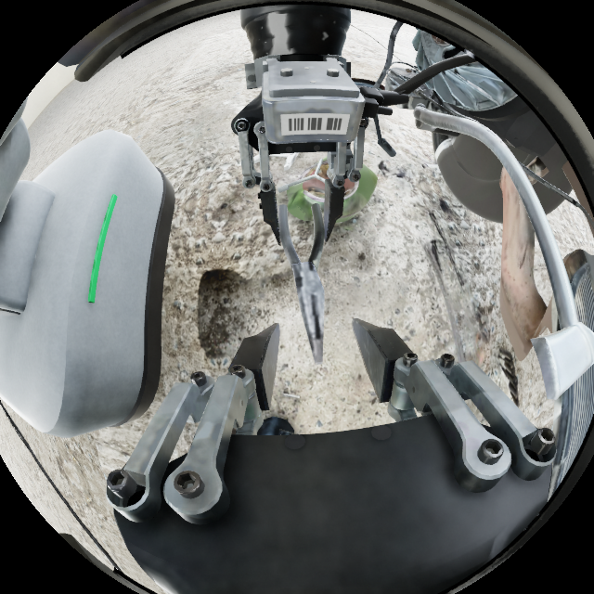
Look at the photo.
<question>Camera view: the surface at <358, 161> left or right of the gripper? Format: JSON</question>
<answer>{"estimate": "right"}</answer>
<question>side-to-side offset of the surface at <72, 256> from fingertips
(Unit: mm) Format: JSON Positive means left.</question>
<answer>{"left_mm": 290}</answer>
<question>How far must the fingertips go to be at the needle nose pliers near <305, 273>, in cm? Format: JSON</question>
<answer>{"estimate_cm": 6}</answer>
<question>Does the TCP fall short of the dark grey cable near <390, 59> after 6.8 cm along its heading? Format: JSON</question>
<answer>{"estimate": true}</answer>
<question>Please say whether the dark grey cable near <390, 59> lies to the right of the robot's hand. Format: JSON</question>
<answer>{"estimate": true}</answer>
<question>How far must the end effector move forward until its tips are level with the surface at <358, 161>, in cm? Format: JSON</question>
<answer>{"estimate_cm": 4}</answer>
